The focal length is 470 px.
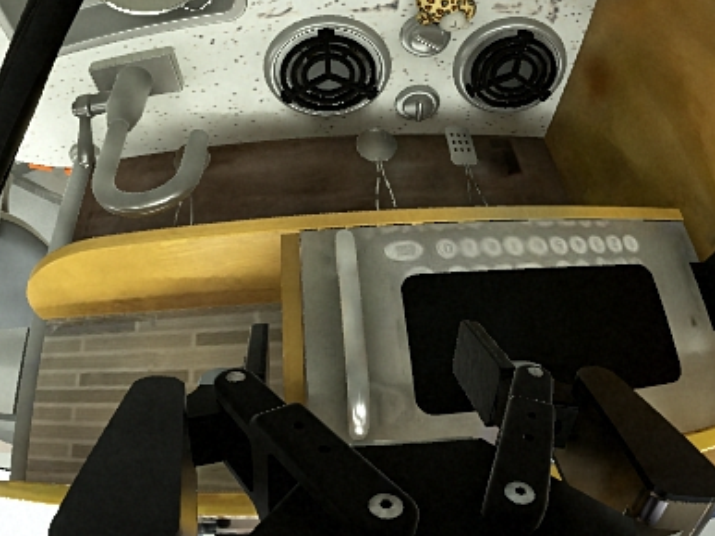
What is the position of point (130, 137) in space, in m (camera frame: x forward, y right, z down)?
(0.515, -0.272, -0.166)

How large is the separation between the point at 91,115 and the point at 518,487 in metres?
0.485

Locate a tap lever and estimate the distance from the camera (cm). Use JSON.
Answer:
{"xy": [85, 139], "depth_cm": 40.6}

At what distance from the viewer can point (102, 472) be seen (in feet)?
0.243

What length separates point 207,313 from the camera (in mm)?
386

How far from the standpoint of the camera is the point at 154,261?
317mm

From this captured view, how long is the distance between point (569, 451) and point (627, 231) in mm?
254

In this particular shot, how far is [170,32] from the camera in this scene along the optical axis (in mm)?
401

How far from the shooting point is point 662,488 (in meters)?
0.078

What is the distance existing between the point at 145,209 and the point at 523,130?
1.505 ft

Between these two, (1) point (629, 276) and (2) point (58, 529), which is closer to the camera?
(2) point (58, 529)

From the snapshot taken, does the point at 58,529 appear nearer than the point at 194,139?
Yes

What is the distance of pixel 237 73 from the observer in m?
0.460

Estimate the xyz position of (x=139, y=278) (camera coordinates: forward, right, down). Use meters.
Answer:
(0.334, -0.167, 0.006)

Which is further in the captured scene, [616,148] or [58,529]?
[616,148]

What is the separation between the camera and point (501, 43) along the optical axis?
432 mm

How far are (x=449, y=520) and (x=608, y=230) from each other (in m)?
0.303

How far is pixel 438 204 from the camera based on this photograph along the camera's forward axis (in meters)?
0.509
